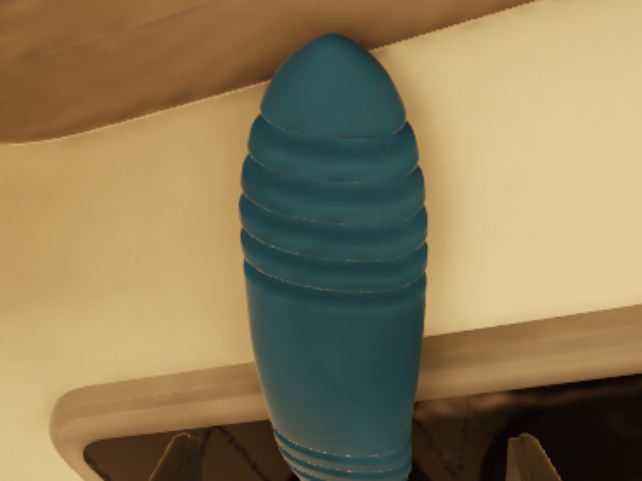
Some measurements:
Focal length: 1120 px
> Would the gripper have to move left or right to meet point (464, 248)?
Right, I think.
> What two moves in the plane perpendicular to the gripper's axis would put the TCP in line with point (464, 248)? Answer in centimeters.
In the gripper frame, pointing the fingers straight at point (464, 248) calls for a shift of 1.5 cm right and 1.7 cm up.
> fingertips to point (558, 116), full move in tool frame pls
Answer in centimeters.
The gripper should go 2.4 cm right, 3.9 cm up and 1.5 cm forward.
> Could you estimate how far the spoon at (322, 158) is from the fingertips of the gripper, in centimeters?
Roughly 3.8 cm.
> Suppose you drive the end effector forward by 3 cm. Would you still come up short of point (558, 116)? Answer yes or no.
No.
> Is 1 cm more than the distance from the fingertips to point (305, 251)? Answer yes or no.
No.
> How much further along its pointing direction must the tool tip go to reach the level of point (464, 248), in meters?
0.027 m forward.
